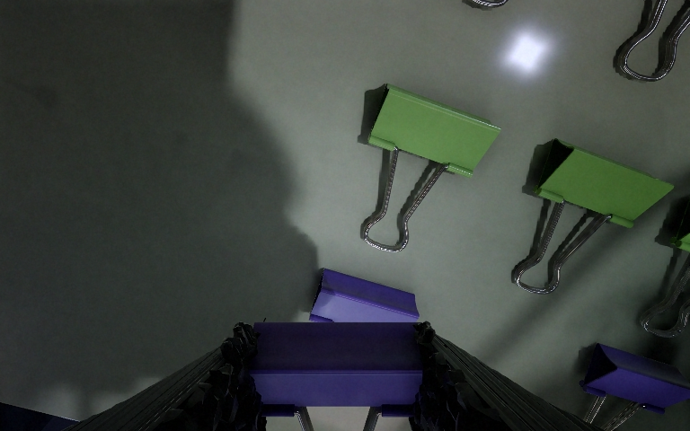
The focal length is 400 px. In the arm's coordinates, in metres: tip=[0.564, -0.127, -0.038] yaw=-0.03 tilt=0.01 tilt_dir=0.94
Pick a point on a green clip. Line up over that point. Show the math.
Green clip: at (473, 135)
Where the gripper would land: (340, 248)
Error right in the picture ≈ 0.037 m
Error up in the picture ≈ 0.039 m
Picture right, in the arm's axes = (cos(yaw), sin(yaw)) = (cos(-0.03), sin(-0.03)) = (1.000, -0.030)
Picture up, in the arm's axes = (-sin(yaw), cos(yaw)) = (0.030, 1.000)
Move = error right × picture right + error up × picture up = 0.037 × (1.000, -0.030) + 0.039 × (0.030, 1.000) = (0.038, 0.038) m
Goal = tip + move = (0.564, -0.127) + (0.038, 0.038) = (0.602, -0.089) m
Length of the move = √(0.038² + 0.038²) = 0.054 m
Already lined up (within 0.02 m)? 0.054 ≥ 0.02, so no
